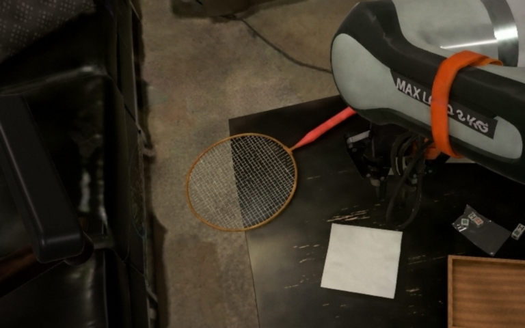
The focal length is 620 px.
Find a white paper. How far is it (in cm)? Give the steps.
Position in the image: (372, 268)
Edges: (326, 253), (398, 265)
Size in the image = sqrt((398 - 326)^2 + (265 - 253)^2) = 73 px
Actual size: about 16.6 cm
Distance from the camera = focal length * actual size / size in the image = 620 * 16.6 / 73 = 141.0 cm
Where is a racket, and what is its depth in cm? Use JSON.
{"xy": [338, 119], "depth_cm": 163.0}
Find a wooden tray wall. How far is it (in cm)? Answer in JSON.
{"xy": [474, 260], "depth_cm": 136.1}
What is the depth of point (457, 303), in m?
1.33
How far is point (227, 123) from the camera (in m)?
2.20
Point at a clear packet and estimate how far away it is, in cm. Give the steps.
Position in the image: (483, 238)
Edges: (460, 216), (502, 244)
Size in the image = sqrt((502 - 460)^2 + (244 - 216)^2) = 50 px
Actual size: about 10.8 cm
Distance from the camera = focal length * actual size / size in the image = 620 * 10.8 / 50 = 133.9 cm
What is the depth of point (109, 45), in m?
2.01
